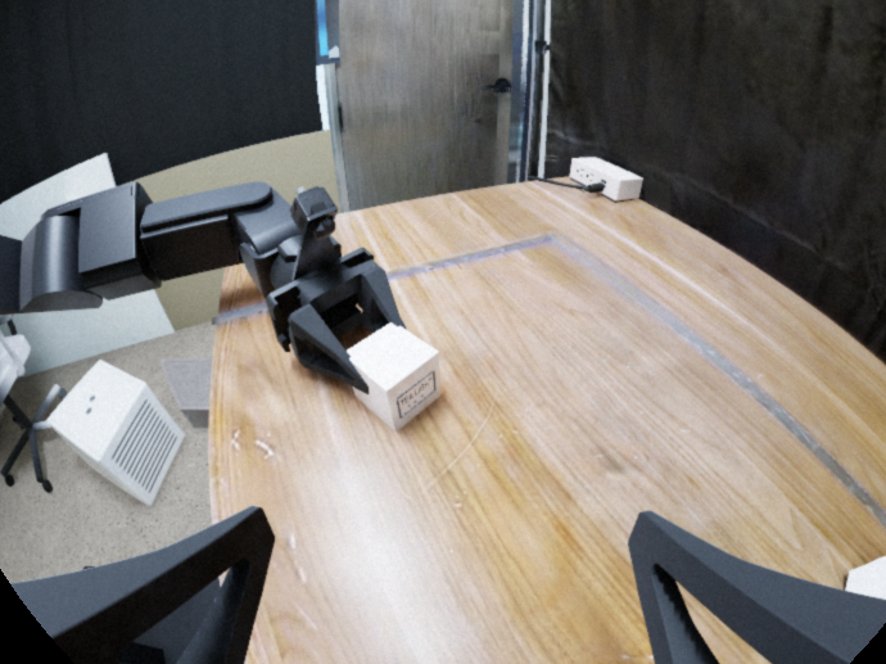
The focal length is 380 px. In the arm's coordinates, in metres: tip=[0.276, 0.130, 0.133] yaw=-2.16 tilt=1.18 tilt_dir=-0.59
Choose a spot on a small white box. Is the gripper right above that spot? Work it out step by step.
Small white box: pixel (403, 378)
Spot straight below the gripper: (455, 603)
Error right in the image ≈ -0.037 m
Error up in the image ≈ 0.139 m
Image right, in the arm's axes = (cos(yaw), sin(yaw)) = (cos(-2.16), sin(-2.16)) = (-0.556, -0.831)
Image up, in the arm's axes = (-sin(yaw), cos(yaw)) = (0.831, -0.556)
Move = error right * image right + error up * image up = -0.037 * (-0.556, -0.831) + 0.139 * (0.831, -0.556) = (0.136, -0.047) m
Goal = tip + move = (0.276, 0.130) + (0.136, -0.047) = (0.412, 0.083) m
Length of the move = sqrt(0.136^2 + (-0.047)^2) = 0.144 m
Lined up (within 0.02 m)? 0.144 >= 0.02, so no
